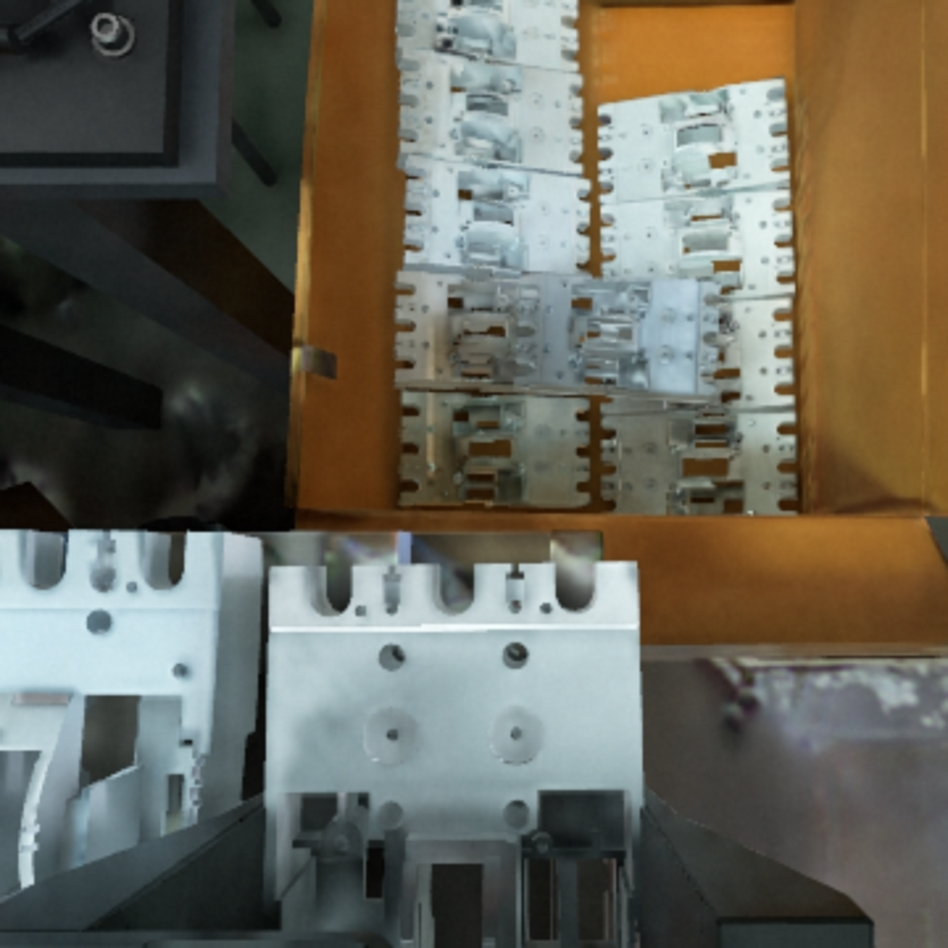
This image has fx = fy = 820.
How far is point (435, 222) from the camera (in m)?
0.56
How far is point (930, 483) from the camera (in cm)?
37.0
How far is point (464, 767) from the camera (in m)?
0.16
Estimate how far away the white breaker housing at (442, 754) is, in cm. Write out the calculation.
Real size: about 7.5 cm
Opposite edges: (266, 754), (641, 754)
Apparent size = 641 - 266 = 375 px
Depth = focal length * real size / apparent size = 820 * 7.5 / 375 = 16.4 cm
